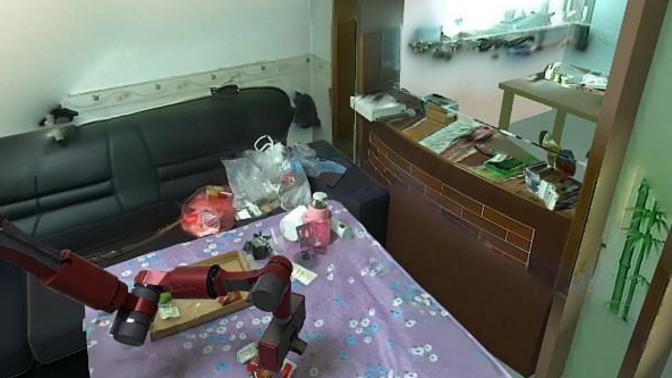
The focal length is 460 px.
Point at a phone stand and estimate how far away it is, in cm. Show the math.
Position in the image: (309, 255)
Edges: (305, 267), (309, 221)
Size in pixels = √((309 − 305)² + (267 − 221)²) = 46 px
Physical size ≈ 14.5 cm
Depth = focal length × physical size ÷ size in pixels = 460 × 14.5 ÷ 46 = 145.0 cm
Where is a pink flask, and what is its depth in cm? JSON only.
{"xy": [323, 220], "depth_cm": 150.0}
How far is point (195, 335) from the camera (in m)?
1.23
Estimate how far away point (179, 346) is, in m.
1.19
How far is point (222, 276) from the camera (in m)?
0.97
